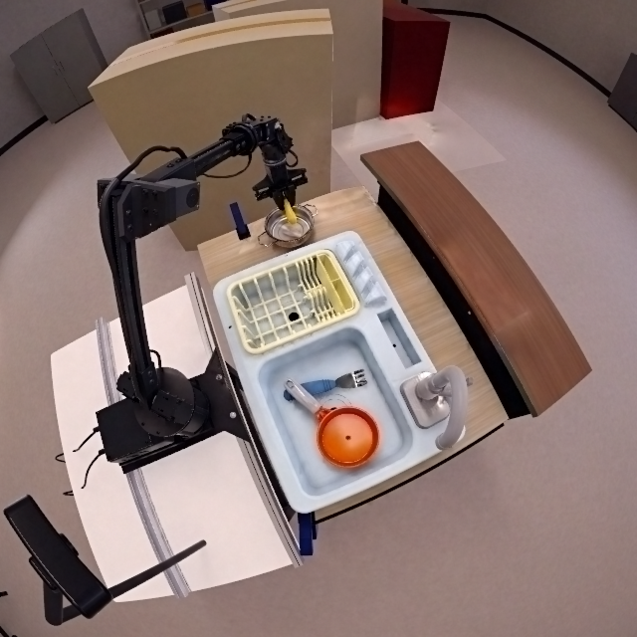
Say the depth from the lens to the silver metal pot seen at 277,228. 0.671m.
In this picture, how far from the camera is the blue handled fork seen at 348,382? 0.511m.
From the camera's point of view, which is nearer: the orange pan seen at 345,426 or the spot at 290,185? The orange pan seen at 345,426.
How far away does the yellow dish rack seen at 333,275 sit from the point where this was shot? 0.533m.
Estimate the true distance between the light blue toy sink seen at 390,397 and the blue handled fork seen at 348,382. 0.076m.
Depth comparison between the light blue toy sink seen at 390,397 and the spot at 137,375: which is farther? The light blue toy sink seen at 390,397.
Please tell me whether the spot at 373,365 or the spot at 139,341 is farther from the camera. The spot at 373,365.
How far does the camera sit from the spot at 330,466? 0.463m.
